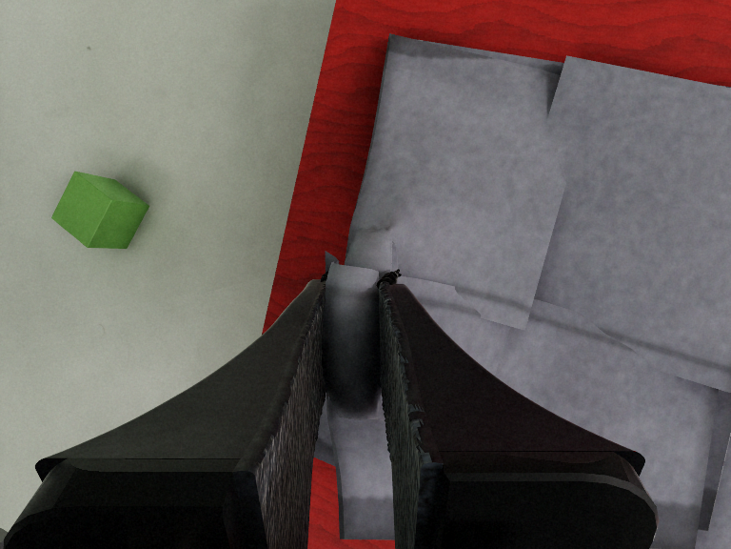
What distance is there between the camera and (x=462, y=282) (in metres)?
0.134

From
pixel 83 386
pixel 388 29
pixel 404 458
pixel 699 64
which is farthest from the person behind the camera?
pixel 83 386

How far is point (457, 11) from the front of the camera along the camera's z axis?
0.172 metres

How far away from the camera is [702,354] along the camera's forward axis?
136mm

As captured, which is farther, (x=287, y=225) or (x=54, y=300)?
(x=54, y=300)

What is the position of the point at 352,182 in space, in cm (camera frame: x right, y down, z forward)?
(-0.5, -3.8, 18.6)

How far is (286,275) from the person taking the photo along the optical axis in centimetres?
19.5

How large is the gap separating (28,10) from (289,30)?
20.9cm

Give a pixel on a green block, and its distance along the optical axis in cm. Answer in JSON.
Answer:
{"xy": [80, 213], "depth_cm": 28.0}

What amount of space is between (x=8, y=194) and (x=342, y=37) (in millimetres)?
301

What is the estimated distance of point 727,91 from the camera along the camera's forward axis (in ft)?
0.474

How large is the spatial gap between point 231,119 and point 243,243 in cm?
7.8

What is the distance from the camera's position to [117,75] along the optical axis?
0.308 metres

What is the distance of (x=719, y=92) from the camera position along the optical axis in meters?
0.144

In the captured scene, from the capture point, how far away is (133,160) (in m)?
0.307

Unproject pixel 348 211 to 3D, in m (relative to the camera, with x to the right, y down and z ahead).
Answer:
(-0.007, -0.026, 0.186)

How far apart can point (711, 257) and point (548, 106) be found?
0.228ft

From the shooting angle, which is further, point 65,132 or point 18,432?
point 18,432
